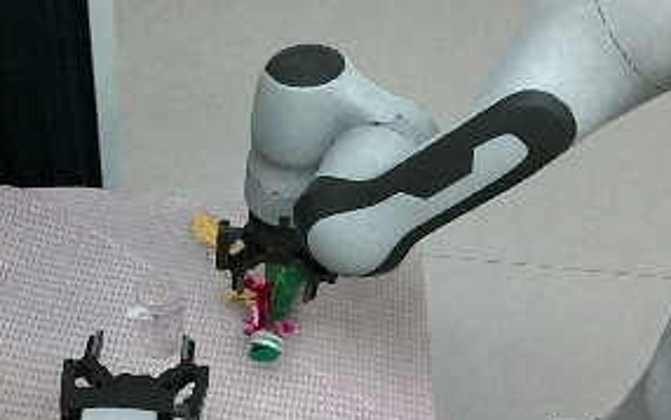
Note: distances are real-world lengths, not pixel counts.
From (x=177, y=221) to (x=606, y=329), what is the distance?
1292 millimetres

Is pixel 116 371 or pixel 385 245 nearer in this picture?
pixel 385 245

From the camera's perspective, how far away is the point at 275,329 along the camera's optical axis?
3.602 ft

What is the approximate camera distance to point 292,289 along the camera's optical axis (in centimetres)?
114.2

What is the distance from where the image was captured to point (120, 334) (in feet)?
3.531

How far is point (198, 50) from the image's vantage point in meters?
2.611

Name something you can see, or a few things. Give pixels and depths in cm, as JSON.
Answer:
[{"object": "clear plastic container", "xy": [158, 343], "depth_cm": 102.6}]

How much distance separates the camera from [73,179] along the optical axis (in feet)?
4.823

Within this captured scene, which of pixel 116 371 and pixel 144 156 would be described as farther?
pixel 144 156

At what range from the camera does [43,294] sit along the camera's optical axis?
1.099 m

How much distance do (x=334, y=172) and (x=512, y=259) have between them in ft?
5.226

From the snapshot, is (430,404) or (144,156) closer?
(430,404)

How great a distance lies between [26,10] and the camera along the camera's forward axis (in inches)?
45.59

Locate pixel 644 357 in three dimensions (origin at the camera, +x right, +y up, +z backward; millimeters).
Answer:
(738, -352, -2064)

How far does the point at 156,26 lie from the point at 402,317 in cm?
180.4

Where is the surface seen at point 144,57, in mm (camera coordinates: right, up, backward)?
(-589, 469, -2553)

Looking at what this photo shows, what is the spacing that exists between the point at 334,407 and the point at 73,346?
332 millimetres

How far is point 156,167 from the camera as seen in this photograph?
225.5 cm
